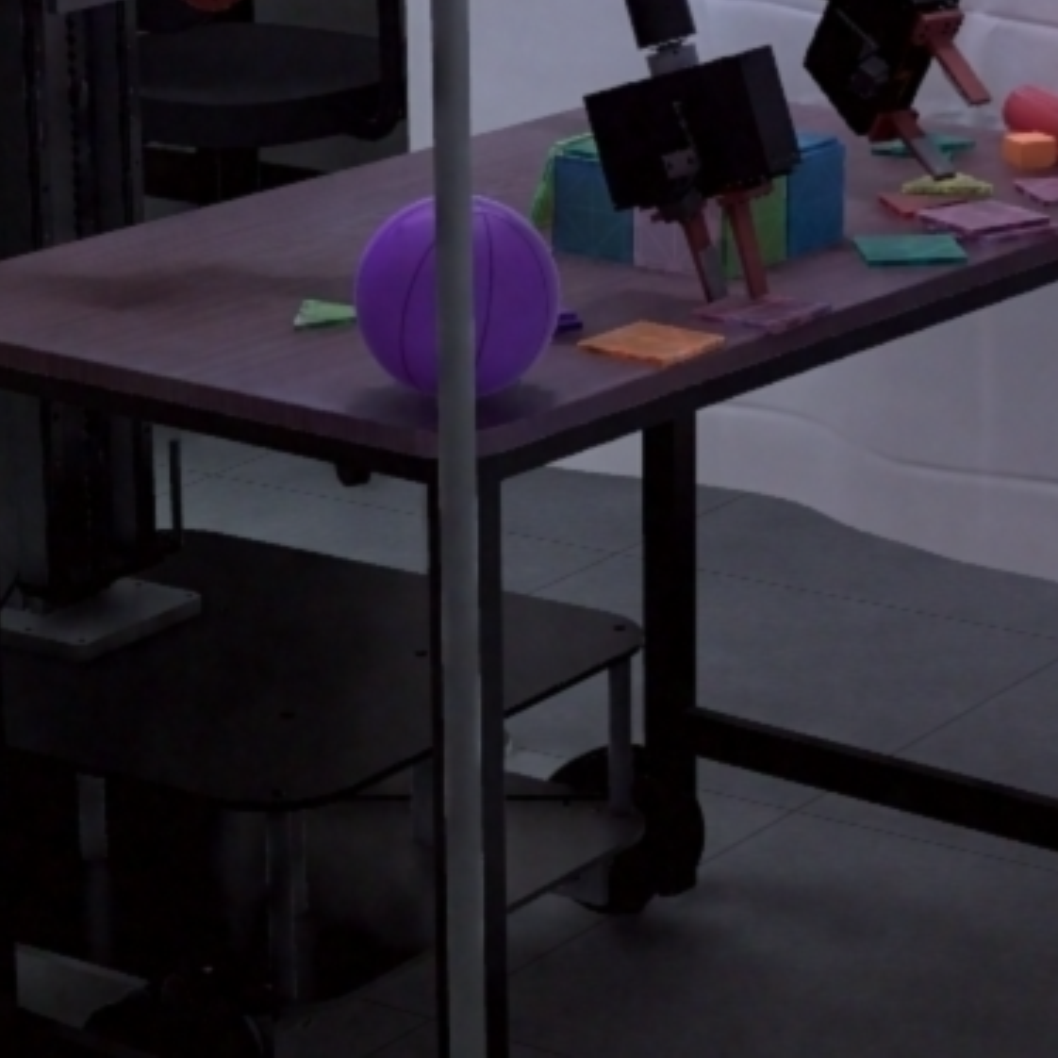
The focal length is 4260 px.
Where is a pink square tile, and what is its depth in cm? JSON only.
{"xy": [770, 306], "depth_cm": 301.8}
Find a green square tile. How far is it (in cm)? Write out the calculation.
Location: (937, 253)
Opposite edges: (857, 252), (961, 249)
Apparent span = √((961 - 857)² + (252 - 249)²) = 104 px
Actual span ≈ 7.7 cm
Distance = focal length · actual span / apparent span = 4260 · 7.7 / 104 = 315.4 cm
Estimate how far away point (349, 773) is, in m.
3.378
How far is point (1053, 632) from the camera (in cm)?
462.6
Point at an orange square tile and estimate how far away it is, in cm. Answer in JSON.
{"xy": [637, 335], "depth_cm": 295.2}
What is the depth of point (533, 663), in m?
3.623
